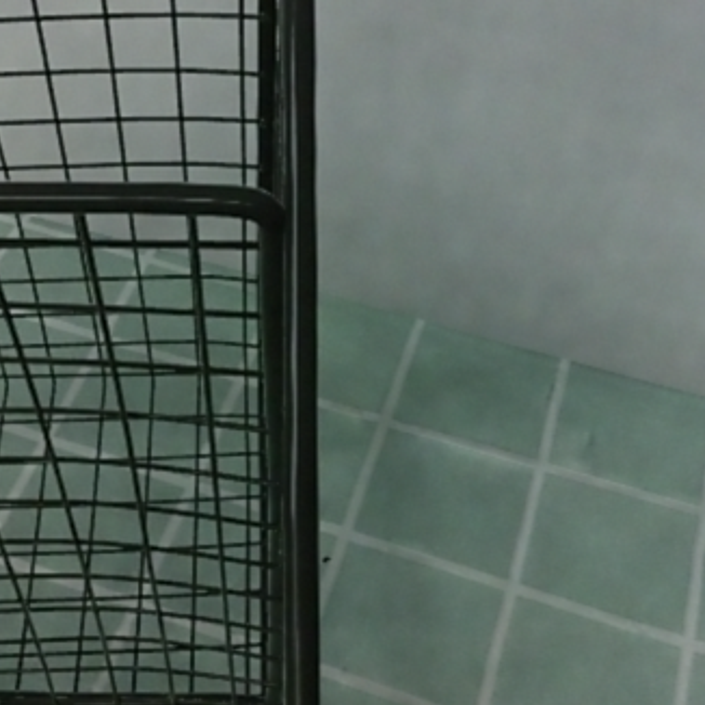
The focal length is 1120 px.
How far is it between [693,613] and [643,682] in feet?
0.08

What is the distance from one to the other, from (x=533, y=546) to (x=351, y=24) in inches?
5.92

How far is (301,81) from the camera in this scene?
0.13 meters

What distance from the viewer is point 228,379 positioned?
346mm

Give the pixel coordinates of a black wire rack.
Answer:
(288, 113)

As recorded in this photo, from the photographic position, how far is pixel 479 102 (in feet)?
0.95

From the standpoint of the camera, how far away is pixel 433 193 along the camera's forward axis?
0.32m

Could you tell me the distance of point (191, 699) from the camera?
0.24 meters

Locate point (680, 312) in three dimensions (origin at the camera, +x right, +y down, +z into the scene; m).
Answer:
(0.094, -0.012, 0.329)

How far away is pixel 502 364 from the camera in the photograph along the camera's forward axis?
0.36 metres

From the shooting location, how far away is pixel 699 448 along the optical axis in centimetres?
33.9

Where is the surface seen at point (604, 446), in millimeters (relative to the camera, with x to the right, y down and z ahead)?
(74, 27, 337)

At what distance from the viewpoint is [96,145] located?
13.59 inches
